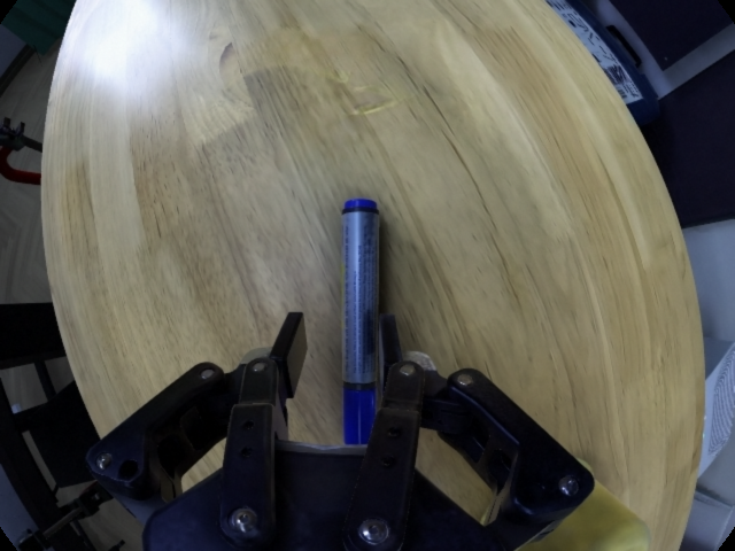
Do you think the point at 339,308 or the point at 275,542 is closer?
the point at 275,542

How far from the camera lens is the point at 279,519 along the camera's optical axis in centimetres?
5.0

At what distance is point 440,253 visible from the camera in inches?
6.32

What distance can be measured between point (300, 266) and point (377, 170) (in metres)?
0.068

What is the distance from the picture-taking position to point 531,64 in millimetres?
164

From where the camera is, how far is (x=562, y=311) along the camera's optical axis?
0.158 m

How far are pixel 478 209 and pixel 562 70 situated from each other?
0.147 metres

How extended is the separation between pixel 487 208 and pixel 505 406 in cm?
11.6

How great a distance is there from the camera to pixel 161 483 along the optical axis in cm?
5.7

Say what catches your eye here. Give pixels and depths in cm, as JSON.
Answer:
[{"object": "blue marker", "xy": [354, 309], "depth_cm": 14.2}]

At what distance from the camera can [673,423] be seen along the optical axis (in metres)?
0.151

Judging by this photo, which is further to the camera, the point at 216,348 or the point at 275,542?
the point at 216,348

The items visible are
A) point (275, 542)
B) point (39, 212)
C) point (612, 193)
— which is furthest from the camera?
point (39, 212)

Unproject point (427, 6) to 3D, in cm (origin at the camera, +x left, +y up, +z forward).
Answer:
(-4.6, 20.5, 16.7)

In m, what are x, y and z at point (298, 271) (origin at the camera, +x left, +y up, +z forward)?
(0.037, 0.002, 0.162)

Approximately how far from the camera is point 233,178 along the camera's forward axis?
16.5cm

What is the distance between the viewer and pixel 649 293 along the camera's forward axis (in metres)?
0.156

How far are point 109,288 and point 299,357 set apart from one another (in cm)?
16.2
